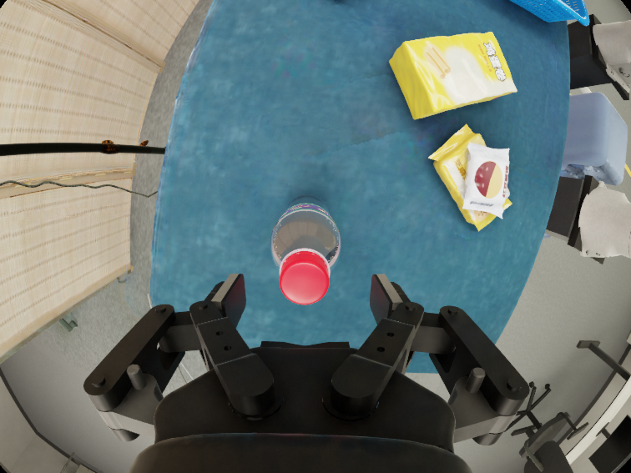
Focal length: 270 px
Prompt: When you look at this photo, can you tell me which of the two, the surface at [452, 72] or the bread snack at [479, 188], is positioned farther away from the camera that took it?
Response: The bread snack at [479, 188]

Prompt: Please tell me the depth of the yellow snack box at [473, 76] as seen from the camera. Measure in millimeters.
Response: 268 millimeters

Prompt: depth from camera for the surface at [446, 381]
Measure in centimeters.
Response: 8.8 centimeters

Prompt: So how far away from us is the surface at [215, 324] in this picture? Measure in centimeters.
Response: 8.6 centimeters

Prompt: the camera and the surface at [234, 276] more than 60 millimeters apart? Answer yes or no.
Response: Yes

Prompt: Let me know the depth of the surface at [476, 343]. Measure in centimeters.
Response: 7.9 centimeters

